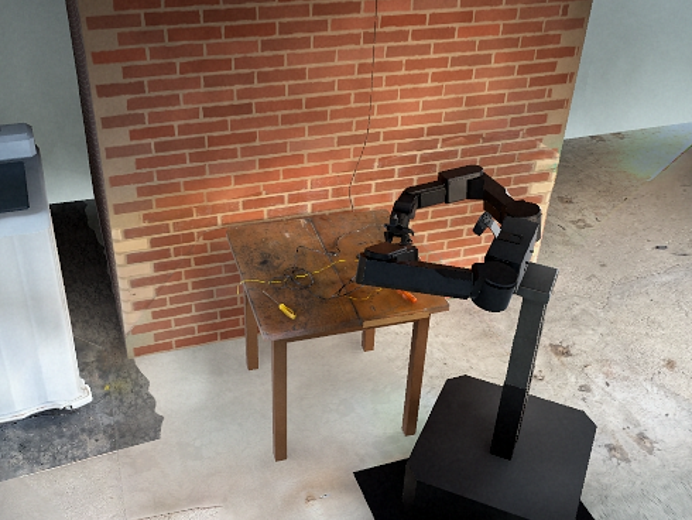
Along the camera's viewing axis, the surface at (304, 479) is 315 cm out.
Measured from the camera, the farther of the surface at (403, 281) and the surface at (332, 493) is the surface at (332, 493).
Going straight from the surface at (38, 349) to the surface at (209, 426) covers 74 cm.
The range from the camera to the surface at (2, 339) is 308 cm.
Of the pair the surface at (335, 342) and the surface at (38, 349), the one farther out is the surface at (335, 342).
Seen from the camera, the surface at (209, 426) lies at a depth of 336 cm.
The estimated distance from the surface at (403, 281) to the surface at (2, 339) is 166 cm.
